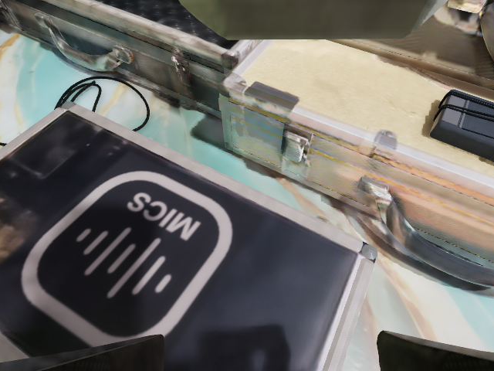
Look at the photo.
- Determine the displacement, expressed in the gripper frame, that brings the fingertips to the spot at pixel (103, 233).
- Left by 9.9 centimetres / up by 2.5 centimetres / forward by 8.1 centimetres.
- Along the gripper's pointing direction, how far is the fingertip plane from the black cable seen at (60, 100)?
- 27.6 centimetres.
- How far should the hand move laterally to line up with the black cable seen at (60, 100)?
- Left by 25.9 centimetres.
